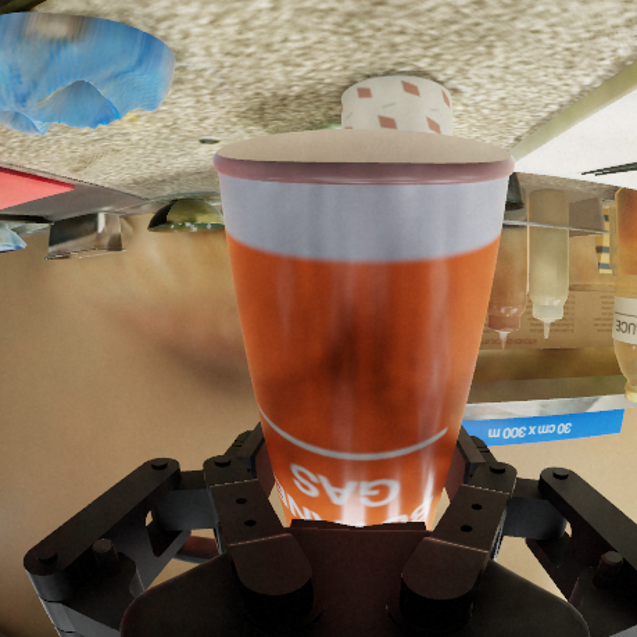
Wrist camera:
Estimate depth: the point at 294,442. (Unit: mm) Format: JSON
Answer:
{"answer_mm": 95}
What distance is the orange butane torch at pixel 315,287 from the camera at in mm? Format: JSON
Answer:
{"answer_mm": 68}
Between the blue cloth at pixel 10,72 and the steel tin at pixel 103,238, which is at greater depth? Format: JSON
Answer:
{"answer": "steel tin"}
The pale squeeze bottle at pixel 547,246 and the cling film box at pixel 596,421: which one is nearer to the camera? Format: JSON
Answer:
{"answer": "pale squeeze bottle"}
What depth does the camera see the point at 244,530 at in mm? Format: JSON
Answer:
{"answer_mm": 69}
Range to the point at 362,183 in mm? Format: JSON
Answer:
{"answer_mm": 56}
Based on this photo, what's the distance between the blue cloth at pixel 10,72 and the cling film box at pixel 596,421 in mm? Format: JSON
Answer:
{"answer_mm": 865}
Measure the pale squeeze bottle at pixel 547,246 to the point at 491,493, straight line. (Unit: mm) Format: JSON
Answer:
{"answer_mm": 552}
